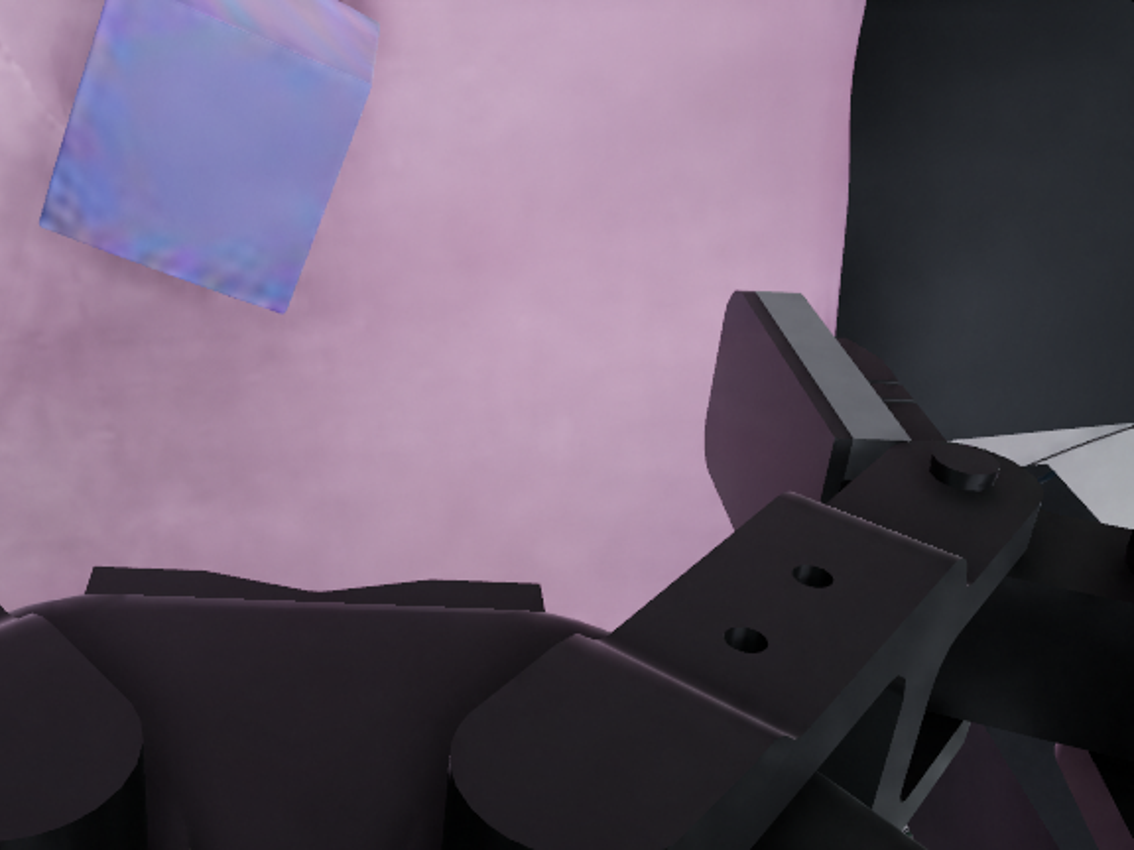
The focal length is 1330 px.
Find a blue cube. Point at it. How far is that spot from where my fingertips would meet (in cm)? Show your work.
Where the fingertips would meet: pixel (339, 331), depth ~ 15.4 cm
Blue cube: pixel (227, 124), depth ~ 32.8 cm
Ahead = object depth - fingertip depth = 32.8 - 15.4 = 17.4 cm
Right of the fingertips ~ -3.3 cm
Down from the fingertips ~ -6.3 cm
Straight-line distance = sqrt(ahead**2 + right**2 + down**2) = sqrt(17.4**2 + (-3.3)**2 + (-6.3)**2) = 18.8 cm
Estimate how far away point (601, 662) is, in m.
0.07
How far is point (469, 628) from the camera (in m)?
0.09
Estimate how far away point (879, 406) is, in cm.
11.8
